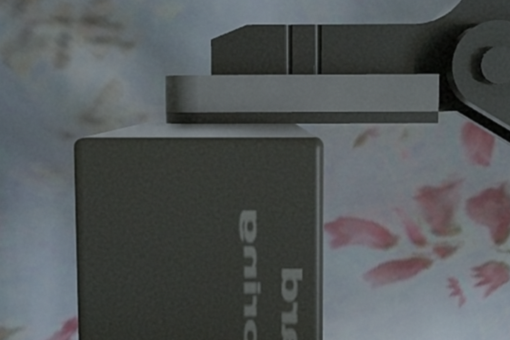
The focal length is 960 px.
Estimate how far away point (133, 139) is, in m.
0.086
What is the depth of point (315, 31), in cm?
13.3
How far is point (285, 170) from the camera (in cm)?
8.6
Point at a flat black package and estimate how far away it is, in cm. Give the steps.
Location: (217, 285)
Opposite edges: (78, 314), (322, 314)
Size in pixels = 322 − 78 = 244 px
Actual size ≈ 2.2 cm
Distance from the camera = focal length × actual size ÷ size in pixels = 960 × 2.2 ÷ 244 = 8.7 cm
